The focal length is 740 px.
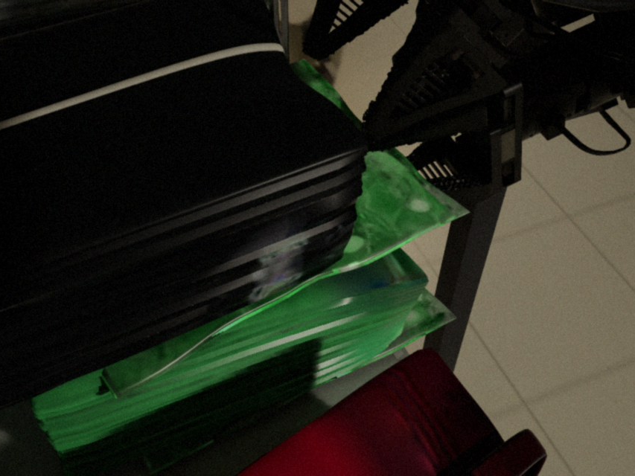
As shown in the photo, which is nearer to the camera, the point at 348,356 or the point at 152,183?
the point at 152,183

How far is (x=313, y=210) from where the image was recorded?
393 millimetres

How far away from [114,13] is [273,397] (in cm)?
26.7

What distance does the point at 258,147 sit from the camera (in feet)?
1.220

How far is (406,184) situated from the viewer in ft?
1.642

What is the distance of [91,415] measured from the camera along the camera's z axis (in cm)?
42.0

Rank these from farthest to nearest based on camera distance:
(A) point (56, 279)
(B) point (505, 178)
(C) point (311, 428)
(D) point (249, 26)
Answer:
(B) point (505, 178) → (D) point (249, 26) → (C) point (311, 428) → (A) point (56, 279)

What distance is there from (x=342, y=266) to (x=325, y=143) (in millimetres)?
102

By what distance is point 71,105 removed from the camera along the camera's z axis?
0.395m

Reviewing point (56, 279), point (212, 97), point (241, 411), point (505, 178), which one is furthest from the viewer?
point (505, 178)

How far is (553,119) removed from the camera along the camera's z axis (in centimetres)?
51.1

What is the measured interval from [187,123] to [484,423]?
218mm

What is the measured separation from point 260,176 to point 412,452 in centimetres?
15.2

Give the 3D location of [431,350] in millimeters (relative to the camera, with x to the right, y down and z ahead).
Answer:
(61, 61, 400)

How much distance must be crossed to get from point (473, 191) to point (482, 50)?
0.164 meters

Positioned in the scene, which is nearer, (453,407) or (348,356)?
(453,407)

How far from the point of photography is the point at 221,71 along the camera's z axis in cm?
42.1

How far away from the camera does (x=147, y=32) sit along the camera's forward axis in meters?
0.437

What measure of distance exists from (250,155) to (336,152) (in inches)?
1.68

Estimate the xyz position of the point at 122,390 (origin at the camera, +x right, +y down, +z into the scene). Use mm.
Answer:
(-104, 81, 395)

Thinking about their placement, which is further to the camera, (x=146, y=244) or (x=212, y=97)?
(x=212, y=97)

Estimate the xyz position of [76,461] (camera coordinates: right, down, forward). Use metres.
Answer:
(-0.146, 0.136, 0.448)

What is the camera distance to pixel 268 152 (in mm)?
370
